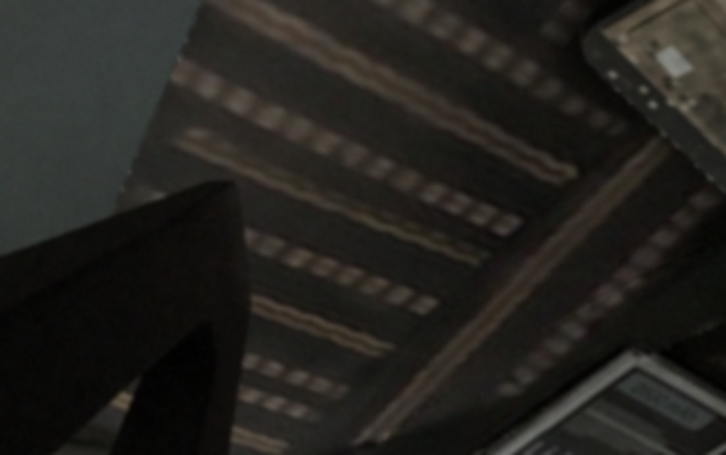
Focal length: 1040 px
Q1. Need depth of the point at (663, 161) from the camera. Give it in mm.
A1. ~230 mm

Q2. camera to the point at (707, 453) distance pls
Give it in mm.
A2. ~302 mm

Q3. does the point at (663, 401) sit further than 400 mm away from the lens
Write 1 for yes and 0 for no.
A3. 0

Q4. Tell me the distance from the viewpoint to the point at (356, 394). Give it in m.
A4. ~0.294 m

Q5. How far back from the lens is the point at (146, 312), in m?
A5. ~0.075 m

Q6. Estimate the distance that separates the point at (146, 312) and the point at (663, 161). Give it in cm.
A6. ~17.8 cm

